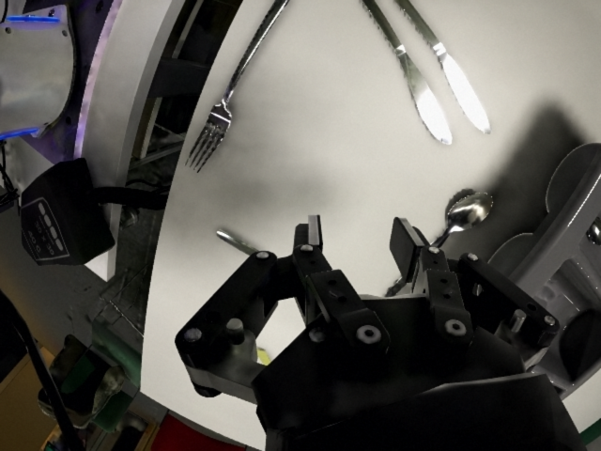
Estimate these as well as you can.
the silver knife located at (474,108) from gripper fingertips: 188 mm
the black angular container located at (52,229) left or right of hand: left
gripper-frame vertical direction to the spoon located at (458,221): down
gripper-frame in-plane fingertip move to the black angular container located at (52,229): 365 mm to the left / 48 mm down
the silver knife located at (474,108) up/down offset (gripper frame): 82 mm up
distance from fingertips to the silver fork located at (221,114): 191 mm
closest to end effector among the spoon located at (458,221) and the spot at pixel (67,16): the spoon located at (458,221)
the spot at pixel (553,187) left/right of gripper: right
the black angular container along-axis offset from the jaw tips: 88 mm
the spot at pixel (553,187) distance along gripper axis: 67 mm
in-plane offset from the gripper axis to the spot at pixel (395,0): 52 mm to the right / 179 mm up
